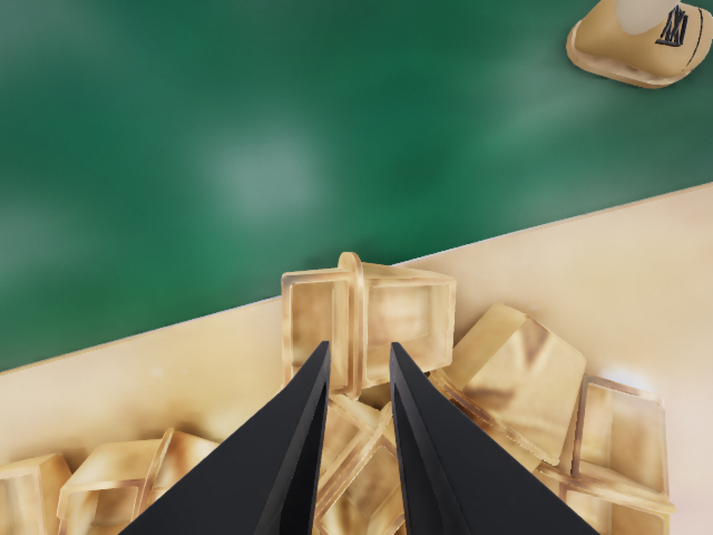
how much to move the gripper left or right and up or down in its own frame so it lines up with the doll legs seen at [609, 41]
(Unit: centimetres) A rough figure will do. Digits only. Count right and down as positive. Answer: [+13, -12]
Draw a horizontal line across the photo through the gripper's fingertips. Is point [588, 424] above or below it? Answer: below
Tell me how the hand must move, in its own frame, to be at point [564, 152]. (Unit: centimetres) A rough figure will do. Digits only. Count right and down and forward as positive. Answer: [+12, -7, +9]
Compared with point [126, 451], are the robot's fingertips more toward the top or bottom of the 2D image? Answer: top
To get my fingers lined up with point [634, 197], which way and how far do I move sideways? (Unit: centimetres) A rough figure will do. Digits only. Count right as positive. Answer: +16
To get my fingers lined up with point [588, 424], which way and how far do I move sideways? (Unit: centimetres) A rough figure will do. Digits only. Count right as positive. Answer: +13
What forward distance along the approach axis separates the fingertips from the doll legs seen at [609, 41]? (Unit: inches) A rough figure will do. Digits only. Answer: 4
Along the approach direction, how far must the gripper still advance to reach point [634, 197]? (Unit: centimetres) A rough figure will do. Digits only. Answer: 8
